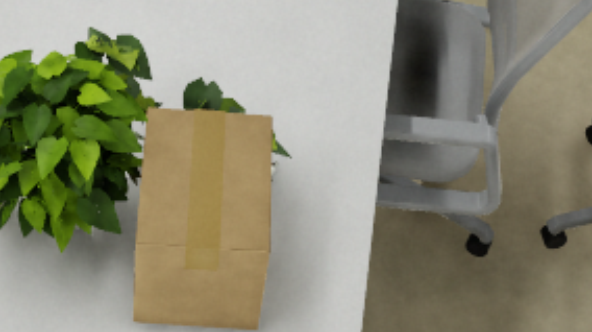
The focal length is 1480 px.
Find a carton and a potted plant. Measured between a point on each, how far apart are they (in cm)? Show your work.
Carton: at (190, 170), depth: about 227.0 cm
Potted plant: at (59, 134), depth: about 224.9 cm
Offset across the image: about 20.7 cm
Depth offset = 227.0 - 224.9 = 2.1 cm
Distance = sqrt(offset across the image^2 + depth offset^2) = sqrt(20.7^2 + 2.1^2) = 20.8 cm
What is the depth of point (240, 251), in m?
2.184
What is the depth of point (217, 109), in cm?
239.7
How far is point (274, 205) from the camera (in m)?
2.517
